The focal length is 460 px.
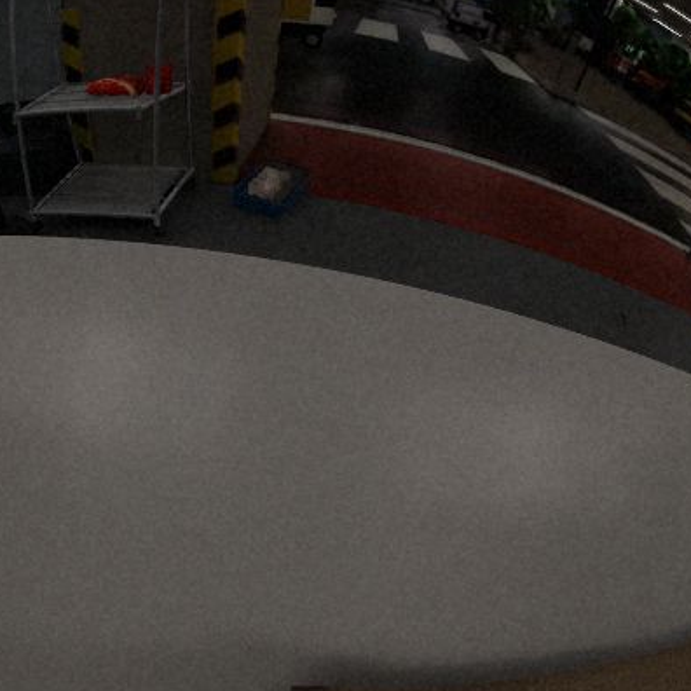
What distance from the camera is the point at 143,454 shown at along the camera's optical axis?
16.2 centimetres

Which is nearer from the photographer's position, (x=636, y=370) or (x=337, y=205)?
(x=636, y=370)

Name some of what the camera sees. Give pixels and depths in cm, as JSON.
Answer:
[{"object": "rack", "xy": [96, 182], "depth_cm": 159.1}]

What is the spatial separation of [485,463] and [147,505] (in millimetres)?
139

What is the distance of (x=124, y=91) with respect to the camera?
1.267m

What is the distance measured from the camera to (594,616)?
148 millimetres

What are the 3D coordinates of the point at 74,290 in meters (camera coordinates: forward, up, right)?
(0.212, 0.034, -0.140)

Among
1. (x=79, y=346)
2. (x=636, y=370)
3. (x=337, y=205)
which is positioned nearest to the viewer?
(x=79, y=346)

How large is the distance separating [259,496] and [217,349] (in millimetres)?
72

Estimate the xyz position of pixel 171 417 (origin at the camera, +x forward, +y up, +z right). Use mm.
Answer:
(174, -28, -70)

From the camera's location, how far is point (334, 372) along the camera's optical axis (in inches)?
8.04

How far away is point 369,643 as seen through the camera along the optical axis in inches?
5.16

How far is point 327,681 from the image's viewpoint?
0.394 ft

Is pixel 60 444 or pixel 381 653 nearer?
pixel 381 653

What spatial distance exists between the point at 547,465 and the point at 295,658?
0.139m

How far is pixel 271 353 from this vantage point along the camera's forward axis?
0.205 m

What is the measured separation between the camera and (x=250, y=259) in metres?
0.246

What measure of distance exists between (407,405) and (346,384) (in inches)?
1.12
